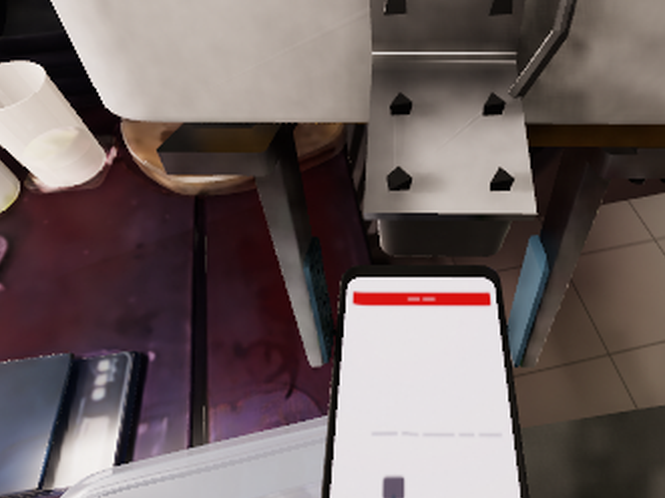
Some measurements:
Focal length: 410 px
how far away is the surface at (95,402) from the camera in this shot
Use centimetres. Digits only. 43.2
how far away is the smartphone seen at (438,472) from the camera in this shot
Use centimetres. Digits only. 13.4
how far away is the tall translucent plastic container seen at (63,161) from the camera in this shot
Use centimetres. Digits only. 61.6
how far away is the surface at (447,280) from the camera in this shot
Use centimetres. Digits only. 18.0
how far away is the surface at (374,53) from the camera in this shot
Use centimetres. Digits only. 8.1
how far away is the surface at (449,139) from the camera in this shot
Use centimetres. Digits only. 6.9
